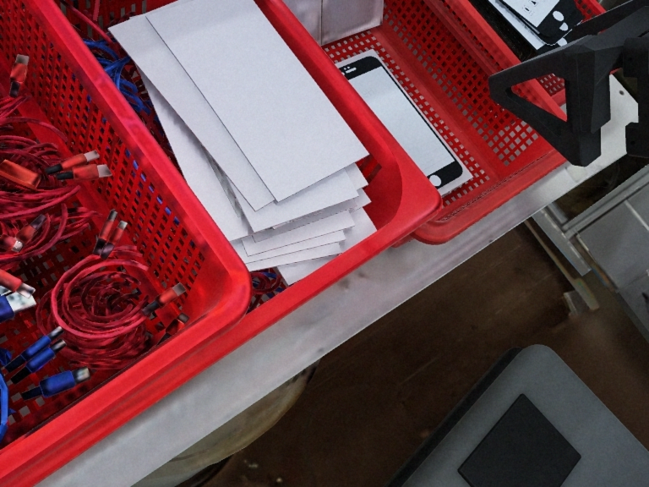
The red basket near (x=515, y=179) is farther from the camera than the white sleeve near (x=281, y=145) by 0.102 metres.
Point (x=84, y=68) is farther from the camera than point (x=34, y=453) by 0.086 metres.
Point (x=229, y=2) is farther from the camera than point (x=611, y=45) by 0.158 metres.
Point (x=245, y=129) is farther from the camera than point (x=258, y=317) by 0.060 metres.
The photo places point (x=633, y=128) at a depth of 0.355 metres.
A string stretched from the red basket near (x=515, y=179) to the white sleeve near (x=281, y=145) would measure 0.213 metres.
